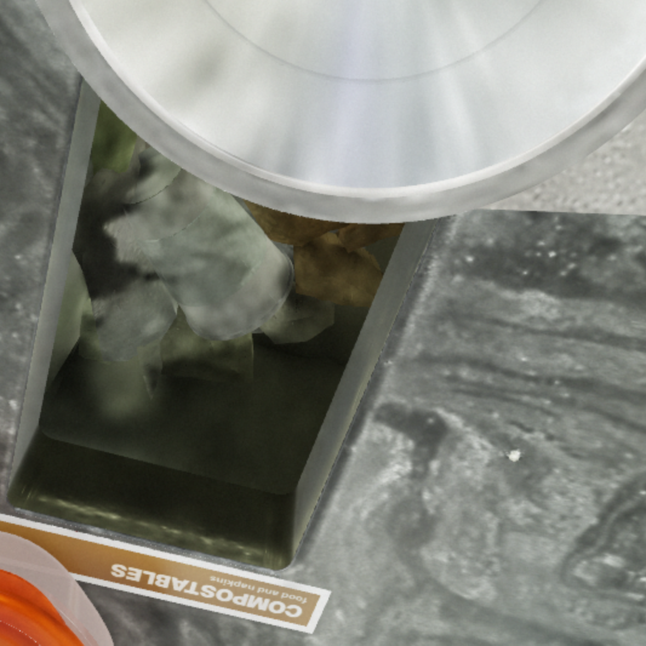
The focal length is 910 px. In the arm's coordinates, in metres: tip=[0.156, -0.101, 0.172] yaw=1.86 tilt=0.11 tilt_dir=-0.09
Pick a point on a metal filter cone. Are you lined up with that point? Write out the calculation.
Metal filter cone: pixel (626, 32)
Going straight down, the gripper lands at: (348, 125)
Error right in the image ≈ 0.043 m
Error up in the image ≈ 0.018 m
Image right, in the arm's axes = (cos(yaw), sin(yaw)) = (cos(1.86), sin(1.86)) = (-0.285, 0.958)
Image up, in the arm's axes = (-sin(yaw), cos(yaw)) = (-0.958, -0.285)
Move = error right · image right + error up · image up = 0.043 · (-0.285, 0.958) + 0.018 · (-0.958, -0.285) = (-0.029, 0.036) m
Target = tip + move = (0.156, -0.101) + (-0.029, 0.036) = (0.127, -0.065) m
Distance to move = √((-0.029)² + 0.036²) = 0.046 m
Lined up (within 0.02 m)? 0.046 ≥ 0.02, so no
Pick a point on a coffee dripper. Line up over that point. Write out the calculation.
Coffee dripper: pixel (539, 4)
Going straight down, the gripper lands at: (348, 125)
Error right in the image ≈ 0.032 m
Error up in the image ≈ 0.020 m
Image right, in the arm's axes = (cos(yaw), sin(yaw)) = (cos(1.86), sin(1.86)) = (-0.285, 0.958)
Image up, in the arm's axes = (-sin(yaw), cos(yaw)) = (-0.958, -0.285)
Move = error right · image right + error up · image up = 0.032 · (-0.285, 0.958) + 0.020 · (-0.958, -0.285) = (-0.028, 0.025) m
Target = tip + move = (0.156, -0.101) + (-0.028, 0.025) = (0.128, -0.076) m
Distance to move = √((-0.028)² + 0.025²) = 0.038 m
Lined up before moving (within 0.02 m)? 0.038 ≥ 0.02, so no
